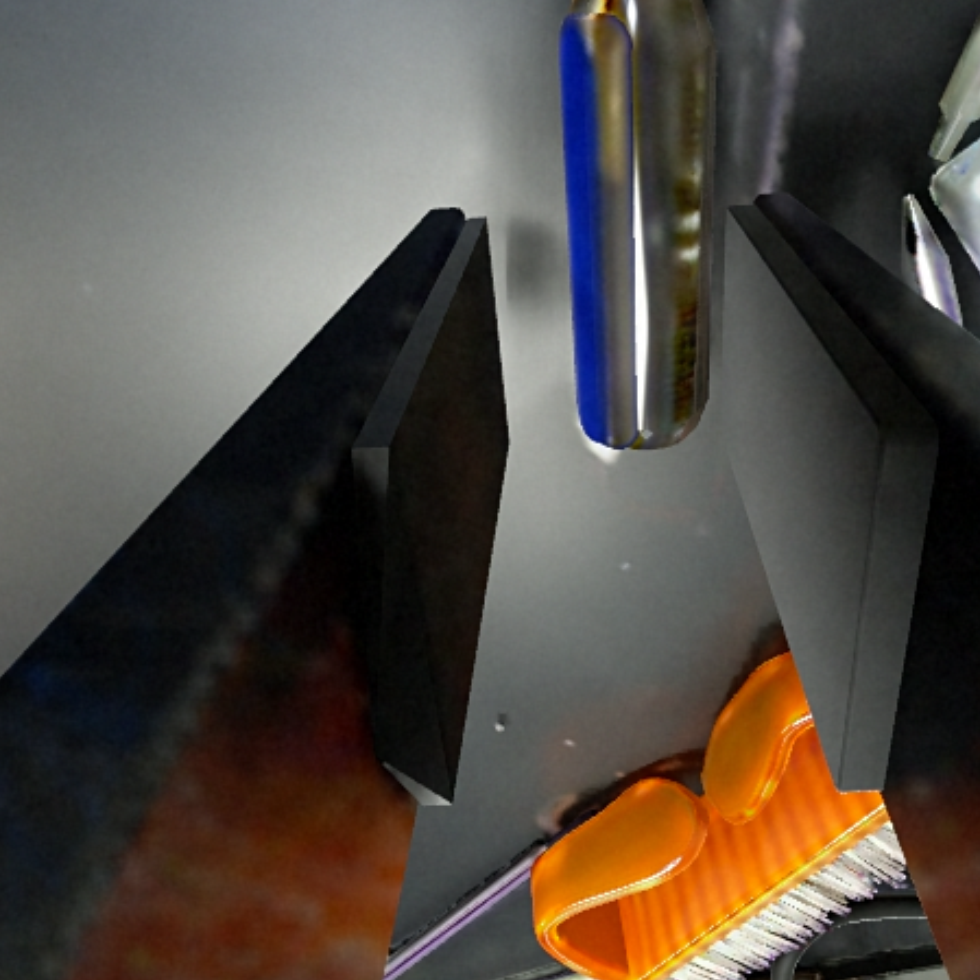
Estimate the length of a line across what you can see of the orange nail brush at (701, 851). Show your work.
Real size: about 4.3 cm
Endpoints: (651, 777), (774, 959)
Size in the image = sqrt((774 - 651)^2 + (959 - 777)^2) = 220 px
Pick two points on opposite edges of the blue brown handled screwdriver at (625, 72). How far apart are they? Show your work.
Real size: about 1.8 cm
Endpoints: (559, 72), (715, 72)
Size in the image = 715 - 559 = 156 px
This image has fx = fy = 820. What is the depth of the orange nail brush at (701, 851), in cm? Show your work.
Depth = focal length * real size / size in the image = 820 * 4.3 / 220 = 16.0 cm
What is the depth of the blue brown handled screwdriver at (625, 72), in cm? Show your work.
Depth = focal length * real size / size in the image = 820 * 1.8 / 156 = 9.5 cm
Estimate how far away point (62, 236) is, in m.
0.11
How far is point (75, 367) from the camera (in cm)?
12.2
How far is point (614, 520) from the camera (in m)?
0.14
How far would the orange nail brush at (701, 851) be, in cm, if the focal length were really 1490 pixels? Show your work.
Depth = focal length * real size / size in the image = 1490 * 4.3 / 220 = 29.1 cm
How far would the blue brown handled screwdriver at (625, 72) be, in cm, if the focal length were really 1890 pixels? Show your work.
Depth = focal length * real size / size in the image = 1890 * 1.8 / 156 = 21.8 cm
